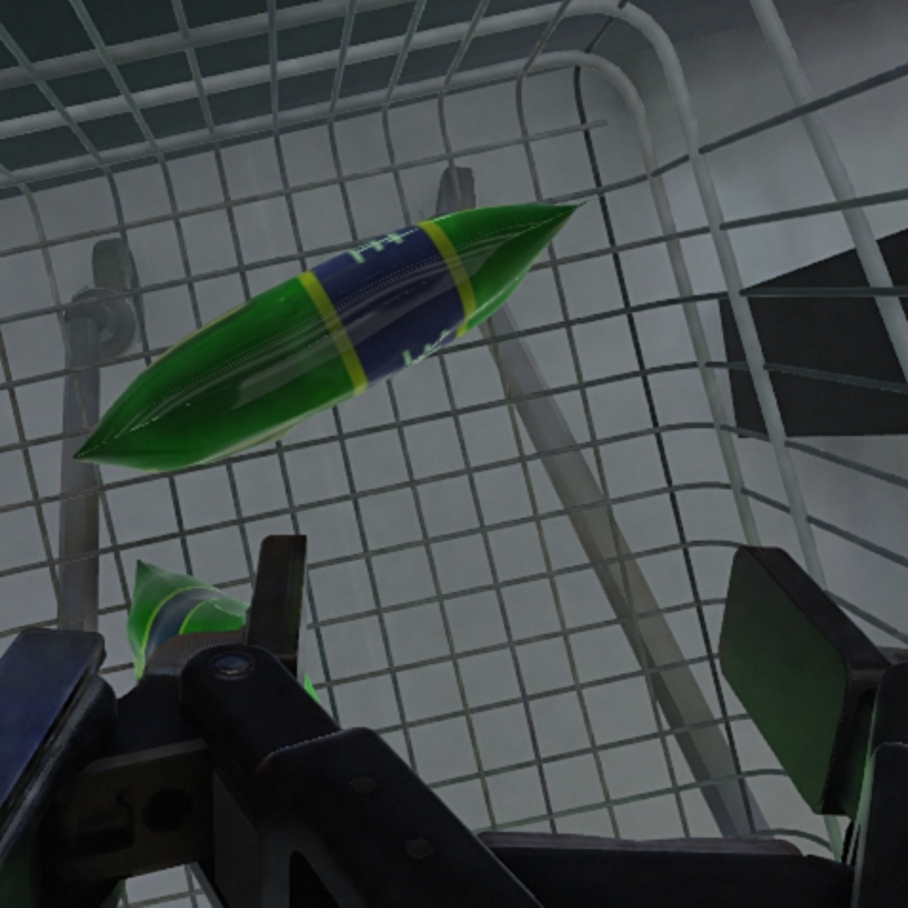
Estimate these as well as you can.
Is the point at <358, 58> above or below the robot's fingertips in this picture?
Above

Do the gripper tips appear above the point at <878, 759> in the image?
Yes

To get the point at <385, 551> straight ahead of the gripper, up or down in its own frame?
down

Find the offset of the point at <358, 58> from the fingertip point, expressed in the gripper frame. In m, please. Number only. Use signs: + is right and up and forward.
(-0.022, 0.085, 0.231)

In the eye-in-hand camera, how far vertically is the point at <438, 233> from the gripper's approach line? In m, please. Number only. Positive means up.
0.032

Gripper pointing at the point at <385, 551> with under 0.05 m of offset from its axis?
No

